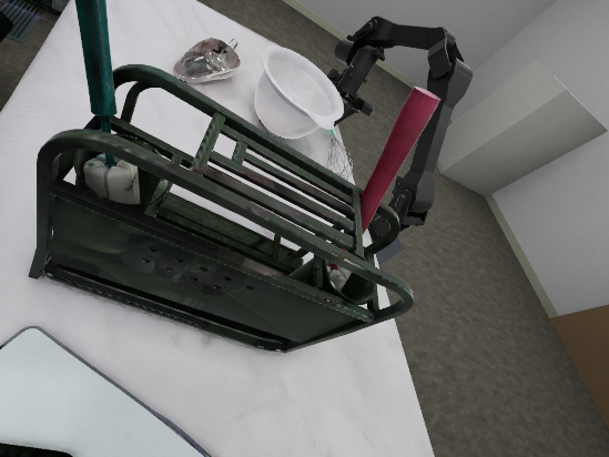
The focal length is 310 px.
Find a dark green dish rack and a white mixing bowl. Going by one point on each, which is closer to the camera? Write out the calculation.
Dark green dish rack: pixel (222, 285), depth ≈ 33.4 cm
White mixing bowl: pixel (298, 90), depth ≈ 78.1 cm
Comparison: 33.4 < 78.1
Closer: dark green dish rack
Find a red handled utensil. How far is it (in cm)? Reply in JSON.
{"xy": [399, 140], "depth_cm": 25.9}
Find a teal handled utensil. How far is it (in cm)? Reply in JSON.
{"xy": [92, 52], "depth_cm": 21.9}
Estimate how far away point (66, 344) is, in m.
0.339
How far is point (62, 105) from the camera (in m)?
0.487
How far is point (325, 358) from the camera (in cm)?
50.2
